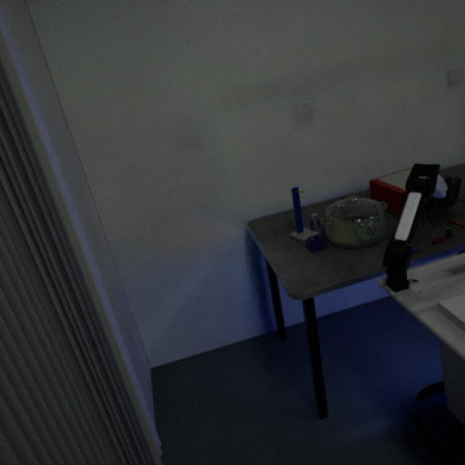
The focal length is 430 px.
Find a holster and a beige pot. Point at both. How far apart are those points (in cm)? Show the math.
Holster: pixel (311, 246), depth ≈ 184.3 cm
Beige pot: pixel (344, 237), depth ≈ 178.3 cm
Offset in the image plane ≈ 13.1 cm
Depth offset = 184.3 - 178.3 = 6.0 cm
Total distance = sqrt(offset in the image plane^2 + depth offset^2) = sqrt(13.1^2 + 6.0^2) = 14.4 cm
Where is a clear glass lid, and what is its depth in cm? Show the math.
Location: (353, 212)
Edge pixels: (326, 208), (382, 208)
Size in the image = 382 - 326 = 56 px
Actual size ≈ 23.1 cm
Distance from the camera = focal length * actual size / size in the image = 430 * 23.1 / 56 = 177.4 cm
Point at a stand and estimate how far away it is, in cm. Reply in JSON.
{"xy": [300, 234], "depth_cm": 199.1}
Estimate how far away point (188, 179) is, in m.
2.123
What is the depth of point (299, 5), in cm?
193.8
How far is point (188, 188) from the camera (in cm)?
214.1
